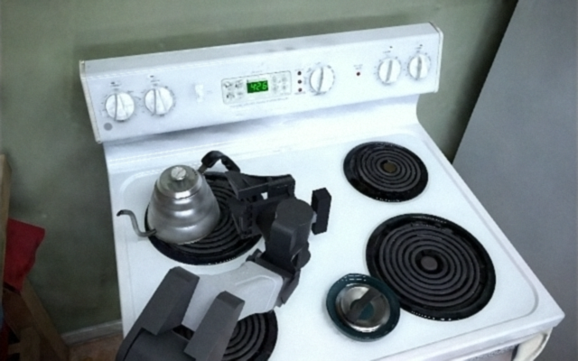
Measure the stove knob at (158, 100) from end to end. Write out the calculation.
Real span ≈ 5.2 cm
Opposite edges: (148, 90), (167, 110)
Span in pixels = √((167 − 148)² + (110 − 90)²) = 28 px
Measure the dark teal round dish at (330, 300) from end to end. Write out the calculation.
Real span ≈ 13.1 cm
Opposite edges: (336, 281), (389, 334)
Span in pixels = √((389 − 336)² + (334 − 281)²) = 75 px
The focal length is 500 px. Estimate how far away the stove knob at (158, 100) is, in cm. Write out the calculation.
Depth = focal length × real span ÷ span in pixels = 500 × 5.2 ÷ 28 = 92.9 cm
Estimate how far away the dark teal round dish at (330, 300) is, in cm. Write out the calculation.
Depth = focal length × real span ÷ span in pixels = 500 × 13.1 ÷ 75 = 87.3 cm
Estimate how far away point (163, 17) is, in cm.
101.7
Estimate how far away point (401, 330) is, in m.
0.86
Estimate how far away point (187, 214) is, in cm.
91.1
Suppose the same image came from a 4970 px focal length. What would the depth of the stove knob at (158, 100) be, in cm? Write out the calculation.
Depth = focal length × real span ÷ span in pixels = 4970 × 5.2 ÷ 28 = 923.0 cm
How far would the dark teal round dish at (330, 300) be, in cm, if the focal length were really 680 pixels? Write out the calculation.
Depth = focal length × real span ÷ span in pixels = 680 × 13.1 ÷ 75 = 118.8 cm
